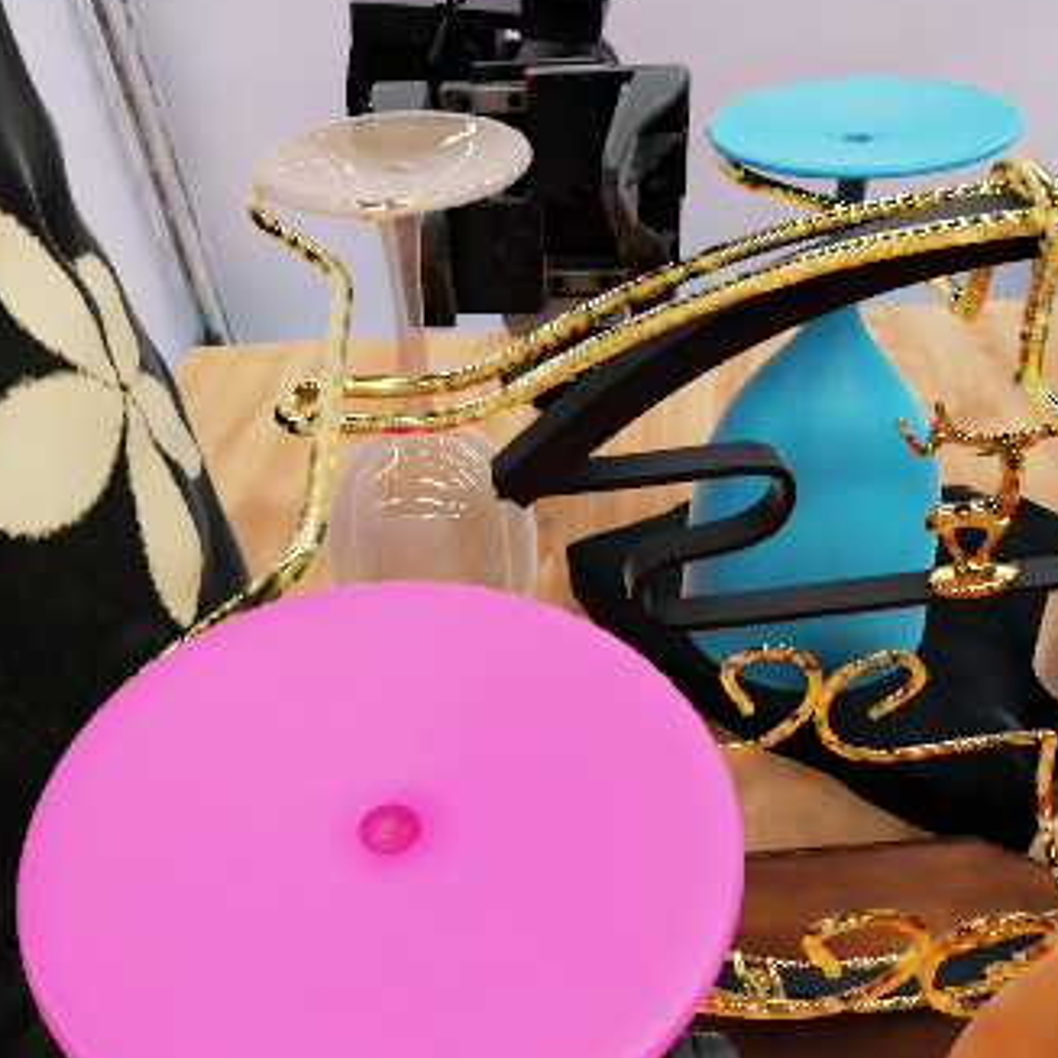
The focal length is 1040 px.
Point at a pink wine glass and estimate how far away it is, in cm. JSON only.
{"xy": [402, 1020], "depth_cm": 9.5}
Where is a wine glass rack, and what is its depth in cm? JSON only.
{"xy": [868, 991], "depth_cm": 26.1}
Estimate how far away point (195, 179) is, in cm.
86.3
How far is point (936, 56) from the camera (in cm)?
73.2
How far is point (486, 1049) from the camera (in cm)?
9.2
